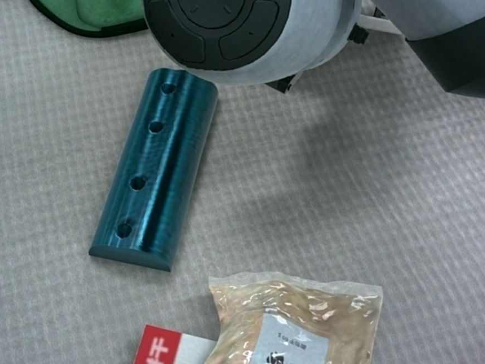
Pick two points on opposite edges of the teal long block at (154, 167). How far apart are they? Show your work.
Physical size ≈ 5.9 cm
Edges: (119, 157), (195, 179)
Size in pixels = √((195 - 119)² + (179 - 157)²) = 79 px
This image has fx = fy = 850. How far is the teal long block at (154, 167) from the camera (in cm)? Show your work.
Distance from the camera = focal length × physical size / size in pixels = 850 × 5.9 / 79 = 63.5 cm
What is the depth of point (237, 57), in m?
0.360
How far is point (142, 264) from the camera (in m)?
0.599
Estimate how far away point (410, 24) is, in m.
0.386
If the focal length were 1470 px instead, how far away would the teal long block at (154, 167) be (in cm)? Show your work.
Distance from the camera = focal length × physical size / size in pixels = 1470 × 5.9 / 79 = 109.8 cm
